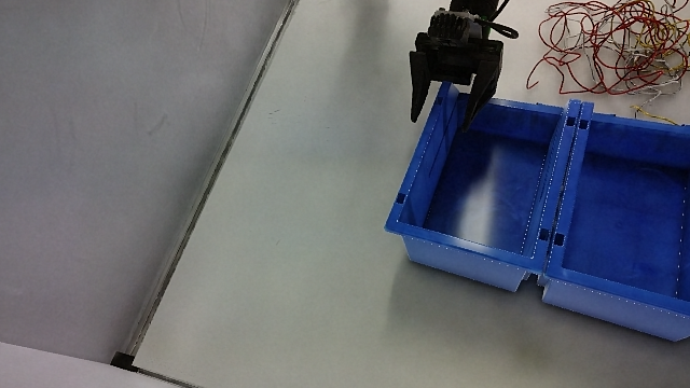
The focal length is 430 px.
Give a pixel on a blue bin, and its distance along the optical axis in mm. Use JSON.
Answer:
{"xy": [477, 213], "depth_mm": 537}

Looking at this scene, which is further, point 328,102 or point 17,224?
point 328,102

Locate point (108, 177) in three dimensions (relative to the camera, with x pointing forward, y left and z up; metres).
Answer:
(0.527, 0.292, 0.021)

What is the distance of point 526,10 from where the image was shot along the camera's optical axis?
68.9 cm

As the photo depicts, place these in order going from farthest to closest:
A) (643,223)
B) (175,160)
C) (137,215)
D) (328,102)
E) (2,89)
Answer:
1. (328,102)
2. (175,160)
3. (137,215)
4. (643,223)
5. (2,89)

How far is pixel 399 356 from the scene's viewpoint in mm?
479

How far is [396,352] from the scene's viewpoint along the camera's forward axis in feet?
1.580

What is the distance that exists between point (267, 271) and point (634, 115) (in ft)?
1.711

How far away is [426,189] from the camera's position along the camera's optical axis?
515 millimetres

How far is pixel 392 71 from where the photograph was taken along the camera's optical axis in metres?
0.690

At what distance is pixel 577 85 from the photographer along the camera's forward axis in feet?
1.964

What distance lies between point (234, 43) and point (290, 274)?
42.9 centimetres

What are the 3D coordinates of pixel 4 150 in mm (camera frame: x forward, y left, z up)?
(411, 327, 42)

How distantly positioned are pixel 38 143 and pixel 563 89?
650mm

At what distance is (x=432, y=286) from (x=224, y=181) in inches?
13.79

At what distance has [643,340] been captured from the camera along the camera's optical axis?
43.5 centimetres

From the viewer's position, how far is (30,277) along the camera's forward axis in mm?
449

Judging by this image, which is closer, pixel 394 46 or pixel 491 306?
pixel 491 306
